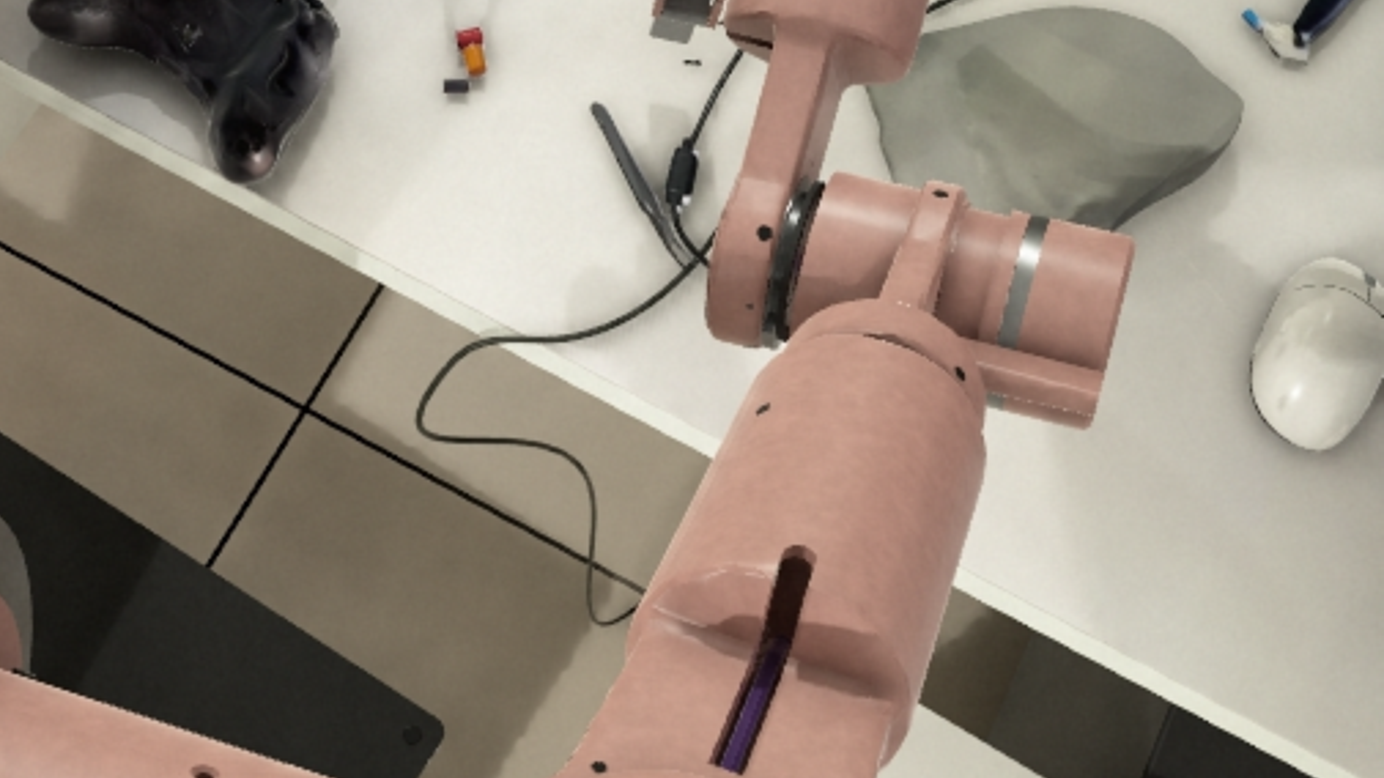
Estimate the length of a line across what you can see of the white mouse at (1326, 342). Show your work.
Physical size ≈ 9.7 cm
Endpoints: (1279, 436), (1362, 271)
Size in pixels = √((1362 − 1279)² + (436 − 271)²) = 185 px
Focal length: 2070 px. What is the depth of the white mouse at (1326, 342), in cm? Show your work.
Distance = focal length × physical size ÷ size in pixels = 2070 × 9.7 ÷ 185 = 108.5 cm
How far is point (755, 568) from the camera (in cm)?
50.4
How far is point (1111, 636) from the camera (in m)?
1.005
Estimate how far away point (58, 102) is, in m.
1.091
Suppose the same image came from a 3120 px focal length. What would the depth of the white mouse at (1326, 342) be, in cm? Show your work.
Distance = focal length × physical size ÷ size in pixels = 3120 × 9.7 ÷ 185 = 163.6 cm
